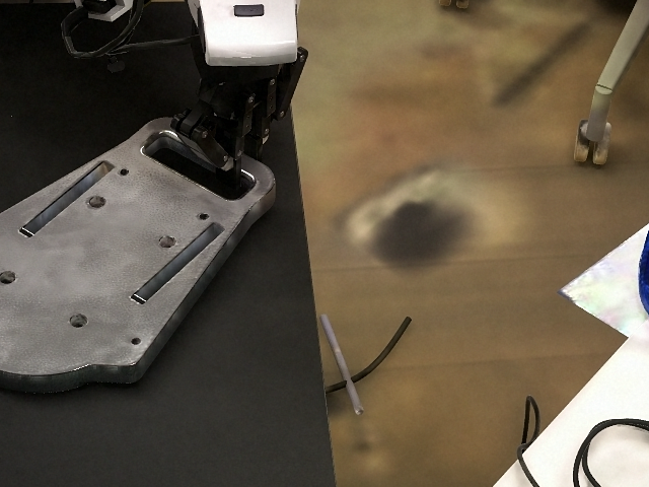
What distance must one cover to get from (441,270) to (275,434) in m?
1.217

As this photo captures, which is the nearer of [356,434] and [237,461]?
[237,461]

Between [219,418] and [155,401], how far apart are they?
0.048m

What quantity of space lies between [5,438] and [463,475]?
1.050m

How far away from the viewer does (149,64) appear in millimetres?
1569

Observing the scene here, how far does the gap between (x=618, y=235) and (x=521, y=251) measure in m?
0.144

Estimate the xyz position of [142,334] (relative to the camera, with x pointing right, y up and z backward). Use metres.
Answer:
(-0.132, -0.066, -1.310)

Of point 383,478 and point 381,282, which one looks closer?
point 383,478

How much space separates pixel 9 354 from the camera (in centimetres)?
129.5

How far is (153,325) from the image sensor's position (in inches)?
51.84

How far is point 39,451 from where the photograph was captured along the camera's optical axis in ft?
4.140

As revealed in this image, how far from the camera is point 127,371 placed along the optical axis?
1.294 meters

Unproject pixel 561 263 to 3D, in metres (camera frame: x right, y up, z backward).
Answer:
(0.327, -0.027, -2.503)

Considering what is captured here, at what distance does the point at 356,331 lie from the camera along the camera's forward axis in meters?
2.392

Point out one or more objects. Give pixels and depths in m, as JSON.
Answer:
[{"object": "grey chair", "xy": [602, 96], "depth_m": 2.541}, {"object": "silver metal plate", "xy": [125, 256], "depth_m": 1.364}]

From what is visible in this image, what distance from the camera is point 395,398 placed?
2313mm

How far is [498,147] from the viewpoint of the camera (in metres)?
2.668

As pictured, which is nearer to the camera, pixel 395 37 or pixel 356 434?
pixel 356 434
